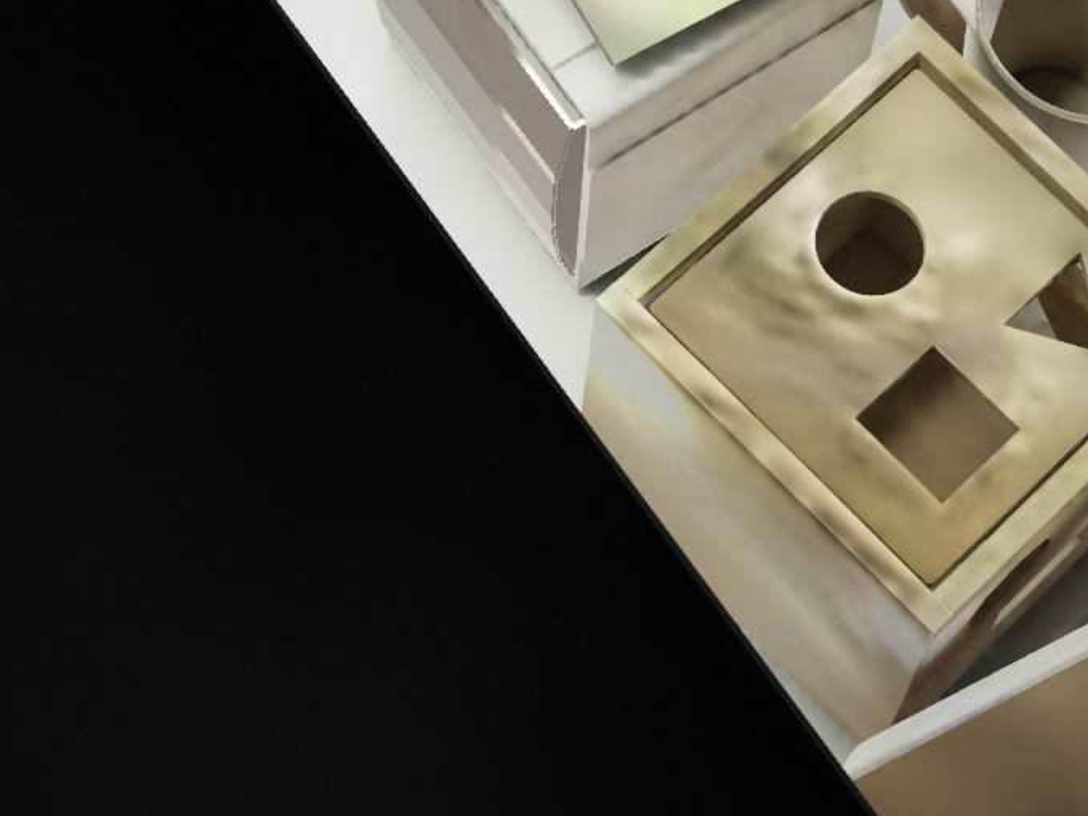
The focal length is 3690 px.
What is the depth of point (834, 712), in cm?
119.0
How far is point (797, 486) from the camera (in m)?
1.074
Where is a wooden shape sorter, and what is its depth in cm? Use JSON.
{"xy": [918, 137], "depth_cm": 113.0}
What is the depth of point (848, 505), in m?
1.080
